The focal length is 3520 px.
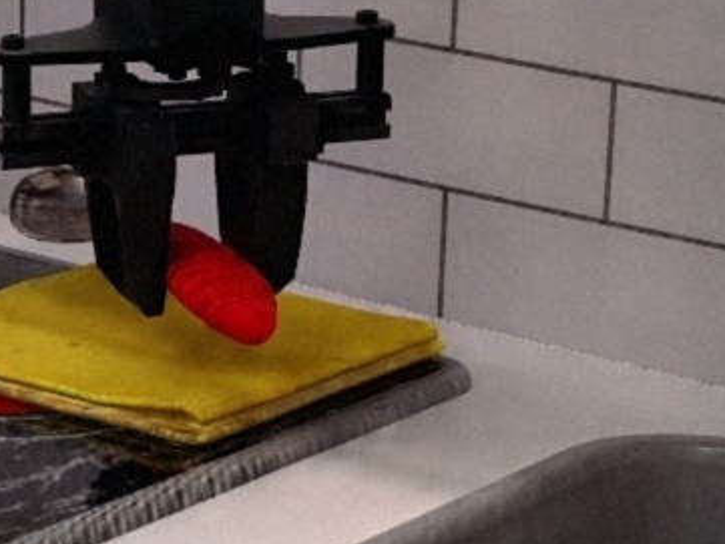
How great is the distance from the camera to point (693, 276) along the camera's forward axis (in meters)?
0.884

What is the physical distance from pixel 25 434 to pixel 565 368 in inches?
6.04

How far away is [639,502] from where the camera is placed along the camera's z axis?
2.685ft

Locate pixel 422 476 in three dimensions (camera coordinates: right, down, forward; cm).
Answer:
(1.4, 4.7, 81.2)

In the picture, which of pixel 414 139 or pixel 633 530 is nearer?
pixel 633 530

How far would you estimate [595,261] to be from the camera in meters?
0.901

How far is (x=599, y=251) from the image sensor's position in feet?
2.951

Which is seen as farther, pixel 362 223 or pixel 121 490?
pixel 362 223

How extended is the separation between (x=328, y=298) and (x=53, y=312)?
0.301ft

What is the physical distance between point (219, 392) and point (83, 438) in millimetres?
34

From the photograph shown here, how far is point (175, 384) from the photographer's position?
83.3 cm

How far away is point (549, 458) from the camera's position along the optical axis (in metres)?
0.806

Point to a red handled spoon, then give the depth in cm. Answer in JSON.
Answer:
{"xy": [213, 267], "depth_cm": 83.0}

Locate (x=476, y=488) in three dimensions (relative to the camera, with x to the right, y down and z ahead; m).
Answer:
(0.026, 0.050, 0.806)

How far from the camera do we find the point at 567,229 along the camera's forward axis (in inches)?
35.59

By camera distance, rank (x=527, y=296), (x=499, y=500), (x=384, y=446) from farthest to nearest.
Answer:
(x=527, y=296)
(x=384, y=446)
(x=499, y=500)

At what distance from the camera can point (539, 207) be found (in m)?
0.908

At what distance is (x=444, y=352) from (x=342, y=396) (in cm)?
5.9
